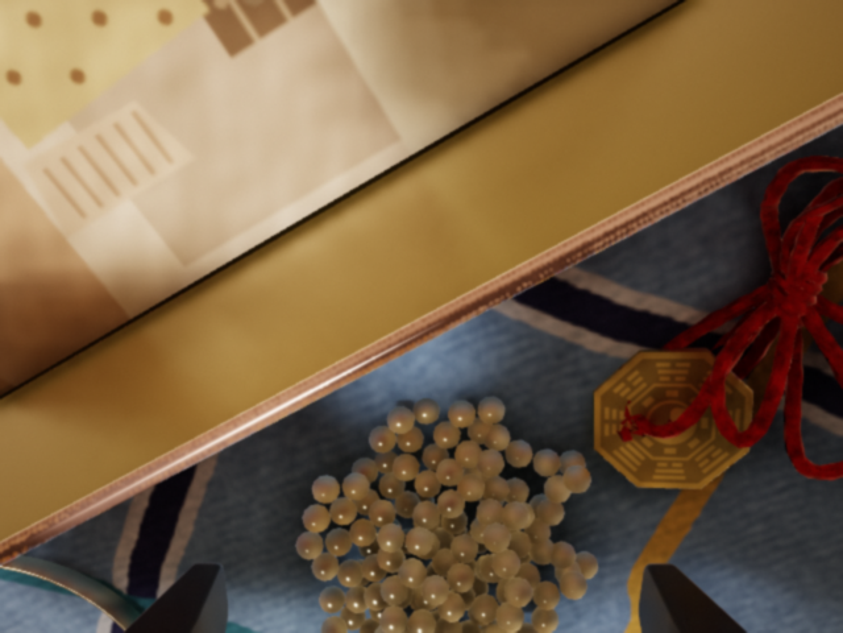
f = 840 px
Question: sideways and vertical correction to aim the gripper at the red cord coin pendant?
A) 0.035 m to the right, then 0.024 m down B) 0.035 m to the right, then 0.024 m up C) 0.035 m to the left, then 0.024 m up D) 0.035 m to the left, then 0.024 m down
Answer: B

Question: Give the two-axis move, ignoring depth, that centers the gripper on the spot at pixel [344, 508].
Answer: 0.014 m to the left, then 0.009 m up

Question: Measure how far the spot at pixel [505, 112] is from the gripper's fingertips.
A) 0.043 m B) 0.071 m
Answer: B

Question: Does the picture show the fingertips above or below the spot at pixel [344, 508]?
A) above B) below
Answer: B

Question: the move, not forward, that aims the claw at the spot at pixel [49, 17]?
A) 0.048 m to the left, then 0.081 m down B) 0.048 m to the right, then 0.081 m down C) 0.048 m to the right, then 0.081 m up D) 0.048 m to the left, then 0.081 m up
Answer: D

